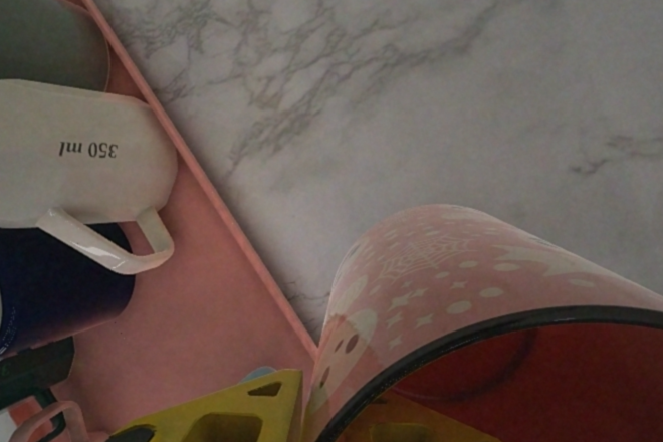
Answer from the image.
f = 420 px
The white mug @ (11, 165) - right of the hand or not?
(1) No
(2) Yes
Answer:
(1) No
Would the white mug @ (11, 165) remain out ahead of the end effector after it moves 20 centimetres forward?
(1) No
(2) Yes
Answer:
(1) No
gripper cam: up or down to line up with the white mug @ (11, 165)?
(1) up
(2) down
Answer:
(1) up
